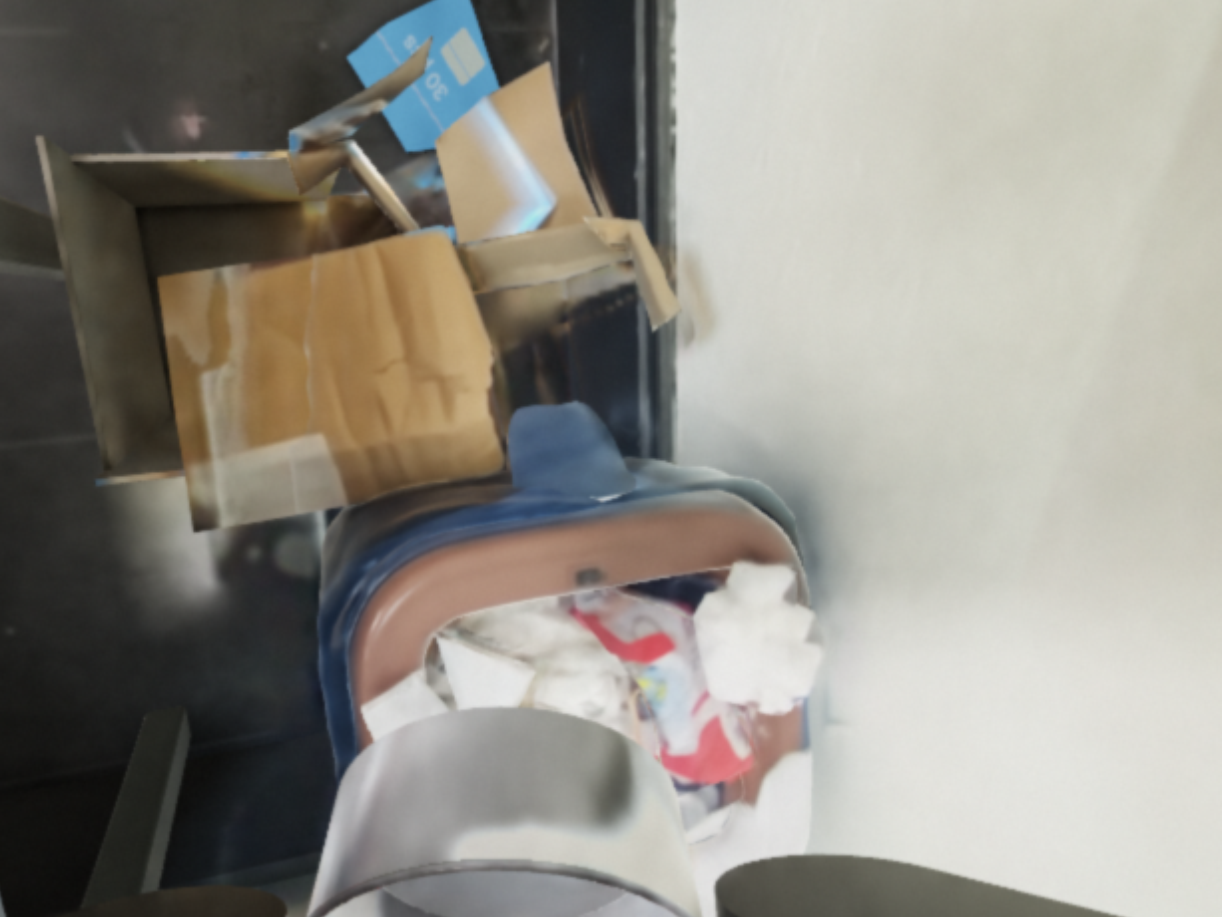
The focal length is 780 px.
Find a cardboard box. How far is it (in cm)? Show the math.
Location: (238, 365)
Endpoints: (79, 351), (612, 217)
Size in pixels = sqrt((612 - 79)^2 + (351 - 217)^2) = 550 px
True size: about 29.5 cm
Distance = focal length * true size / size in pixels = 780 * 29.5 / 550 = 41.8 cm
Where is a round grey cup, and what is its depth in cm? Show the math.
Location: (511, 770)
Endpoints: (315, 886), (695, 886)
Size in pixels = 695 - 315 = 380 px
True size: about 3.6 cm
Distance = focal length * true size / size in pixels = 780 * 3.6 / 380 = 7.4 cm
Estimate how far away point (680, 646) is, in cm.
38.4
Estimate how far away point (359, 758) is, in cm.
8.4
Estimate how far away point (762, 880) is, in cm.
8.0
